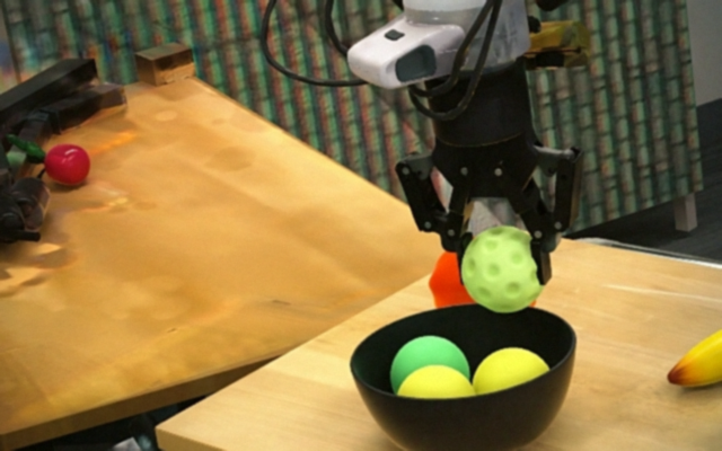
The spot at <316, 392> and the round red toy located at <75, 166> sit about 4 feet from each other.
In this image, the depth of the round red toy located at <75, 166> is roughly 9 feet.
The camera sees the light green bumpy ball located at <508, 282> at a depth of 5 feet.
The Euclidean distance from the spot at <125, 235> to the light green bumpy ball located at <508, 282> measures 3 feet.
